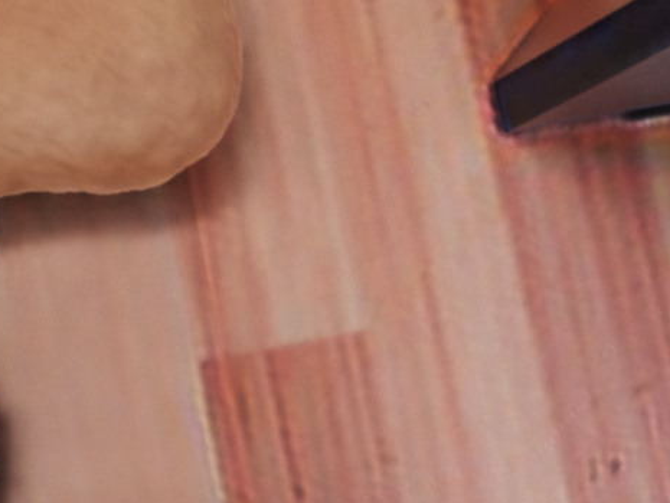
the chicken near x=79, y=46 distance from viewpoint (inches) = 7.4
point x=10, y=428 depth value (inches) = 8.3
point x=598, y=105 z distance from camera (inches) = 9.2
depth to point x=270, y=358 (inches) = 8.8
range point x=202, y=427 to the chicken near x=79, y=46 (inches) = 2.7
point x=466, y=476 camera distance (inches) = 9.0
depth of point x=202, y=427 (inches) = 8.6
